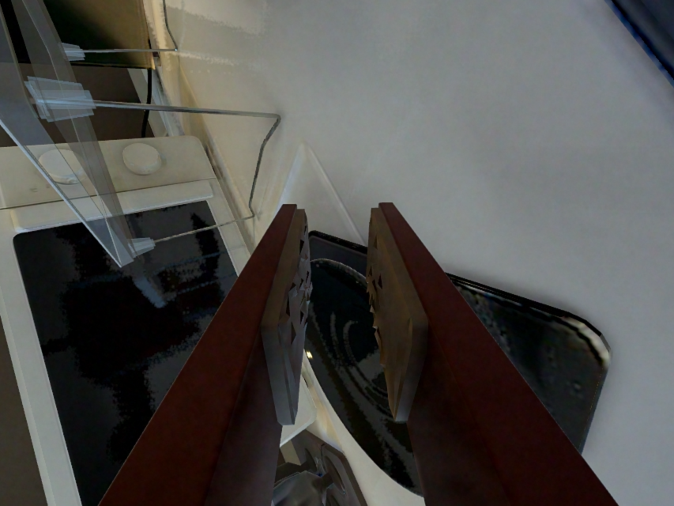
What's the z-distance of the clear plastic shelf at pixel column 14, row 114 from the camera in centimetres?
12.4 cm.
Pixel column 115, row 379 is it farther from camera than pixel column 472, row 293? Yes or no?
Yes.
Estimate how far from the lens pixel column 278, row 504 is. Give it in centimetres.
32.8 cm.
